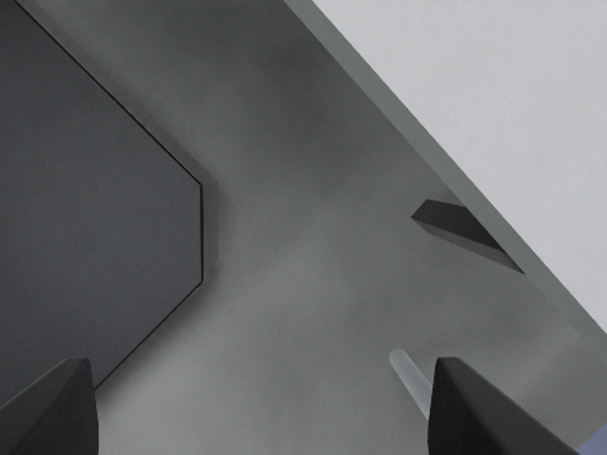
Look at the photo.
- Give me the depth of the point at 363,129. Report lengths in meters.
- 1.011 m
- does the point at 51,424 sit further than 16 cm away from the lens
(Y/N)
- N
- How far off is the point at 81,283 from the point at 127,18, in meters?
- 0.369 m
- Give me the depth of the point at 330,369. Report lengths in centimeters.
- 102.9 cm
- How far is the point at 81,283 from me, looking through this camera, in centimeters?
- 76.8 cm
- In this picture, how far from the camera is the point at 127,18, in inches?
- 39.1 in
